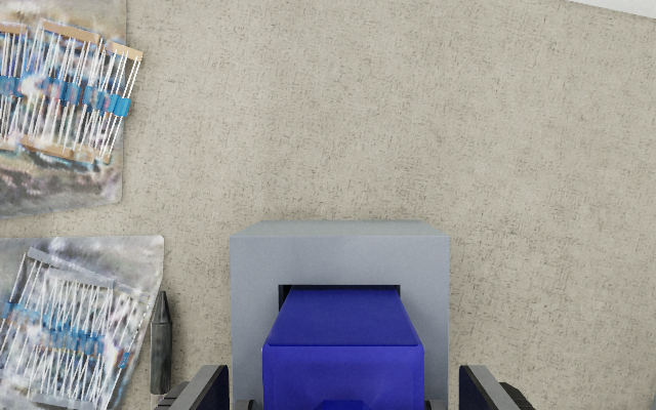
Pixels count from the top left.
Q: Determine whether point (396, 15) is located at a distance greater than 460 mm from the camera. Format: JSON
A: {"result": false}
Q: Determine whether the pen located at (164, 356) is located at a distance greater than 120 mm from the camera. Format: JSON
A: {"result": true}
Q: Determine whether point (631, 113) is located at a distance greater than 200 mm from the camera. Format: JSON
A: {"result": true}
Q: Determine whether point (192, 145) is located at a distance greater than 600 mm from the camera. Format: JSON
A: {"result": false}
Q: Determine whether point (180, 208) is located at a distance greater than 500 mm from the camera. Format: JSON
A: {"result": false}
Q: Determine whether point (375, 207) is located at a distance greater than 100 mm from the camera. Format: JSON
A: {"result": true}
